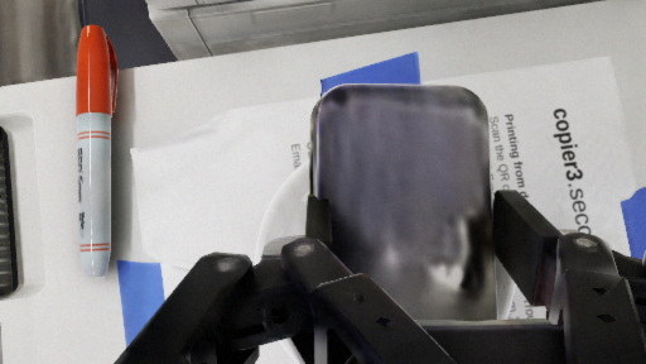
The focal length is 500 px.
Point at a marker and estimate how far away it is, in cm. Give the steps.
Location: (88, 156)
Opposite edges: (93, 112), (93, 277)
Span in the image = 277 - 112 = 165 px
Physical span ~ 8.7 cm
Depth = focal length * physical span / span in the image = 500 * 8.7 / 165 = 26.4 cm
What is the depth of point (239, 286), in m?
0.11
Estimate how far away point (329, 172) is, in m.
0.16
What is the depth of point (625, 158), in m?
0.28
